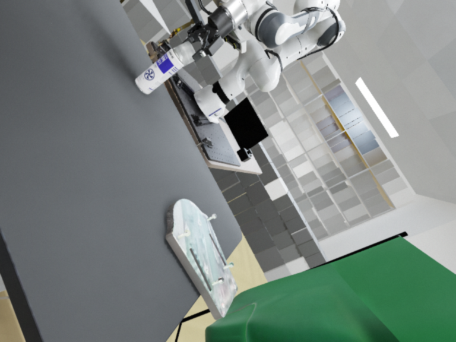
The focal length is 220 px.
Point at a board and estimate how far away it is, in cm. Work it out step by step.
Position in the image: (198, 259)
Opposite edges: (175, 201), (233, 298)
Apparent size = √((233 - 175)² + (298 - 201)²) = 113 px
True size ≈ 27.5 cm
Distance = focal length × true size / apparent size = 220 × 27.5 / 113 = 53.5 cm
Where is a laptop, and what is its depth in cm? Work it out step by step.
Position in the image: (243, 119)
Opposite edges: (234, 106), (255, 144)
Apparent size = √((255 - 234)² + (144 - 106)²) = 43 px
True size ≈ 33.7 cm
Distance = focal length × true size / apparent size = 220 × 33.7 / 43 = 172.4 cm
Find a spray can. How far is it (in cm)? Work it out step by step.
Position in the image: (156, 79)
Opposite edges: (139, 89), (179, 55)
Apparent size = √((179 - 139)² + (89 - 55)²) = 52 px
True size ≈ 17.3 cm
Distance = focal length × true size / apparent size = 220 × 17.3 / 52 = 73.2 cm
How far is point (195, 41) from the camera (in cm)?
73.9
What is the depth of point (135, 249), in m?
0.391
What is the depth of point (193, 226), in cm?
55.2
